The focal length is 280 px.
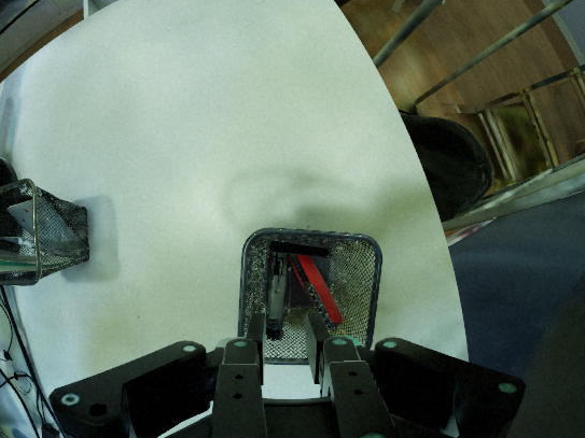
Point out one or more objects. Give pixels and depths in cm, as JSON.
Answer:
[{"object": "mesh basket", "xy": [245, 287], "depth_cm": 17.9}, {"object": "red pocket knife", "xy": [311, 285], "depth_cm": 24.6}]

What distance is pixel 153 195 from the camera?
283mm

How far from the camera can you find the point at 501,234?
2.706 feet

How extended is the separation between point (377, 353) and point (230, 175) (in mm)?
243

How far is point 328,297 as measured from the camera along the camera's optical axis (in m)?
0.241

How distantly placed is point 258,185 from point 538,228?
37.37 inches

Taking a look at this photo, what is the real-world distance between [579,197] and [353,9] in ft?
4.294

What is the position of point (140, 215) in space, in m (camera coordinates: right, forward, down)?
(-0.170, 0.281, -0.004)

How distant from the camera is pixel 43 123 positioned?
27.0 cm

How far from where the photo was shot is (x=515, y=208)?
0.318 m

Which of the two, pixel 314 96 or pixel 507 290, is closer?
pixel 314 96

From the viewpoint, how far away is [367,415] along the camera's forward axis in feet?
0.157

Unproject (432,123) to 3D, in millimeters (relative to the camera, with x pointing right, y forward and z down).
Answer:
(432, 749, -292)

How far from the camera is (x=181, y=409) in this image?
78 mm

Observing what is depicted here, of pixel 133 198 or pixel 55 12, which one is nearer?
pixel 133 198

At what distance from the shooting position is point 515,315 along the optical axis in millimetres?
397

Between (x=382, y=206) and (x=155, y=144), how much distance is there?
26.7 centimetres
